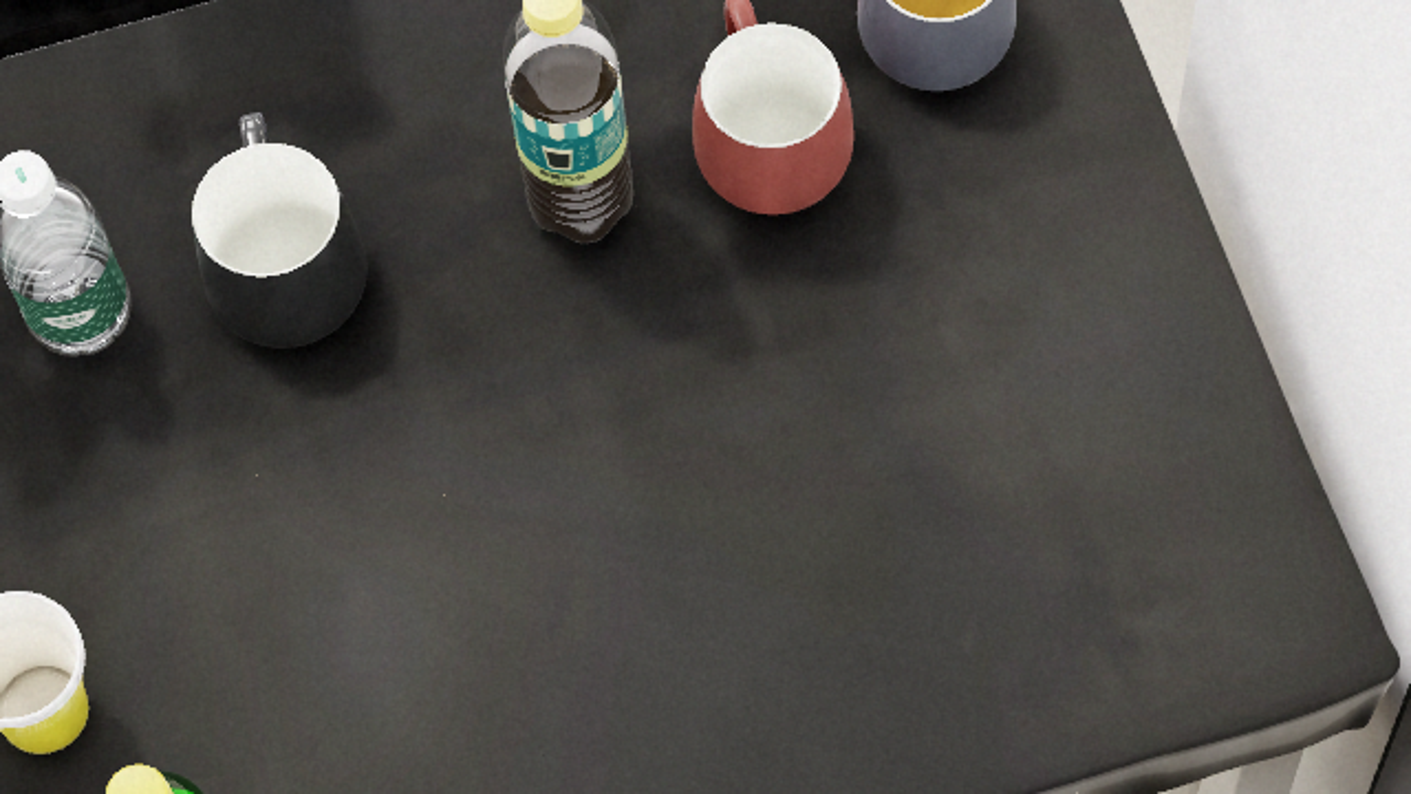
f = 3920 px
dist the cola bottle at <589, 162> to the yellow cup at <73, 706> in feet?
Answer: The distance is about 1.3 ft.
Would you mind estimating how wide the black cup at <276, 270> is in feet?
Answer: Looks like 0.3 ft.
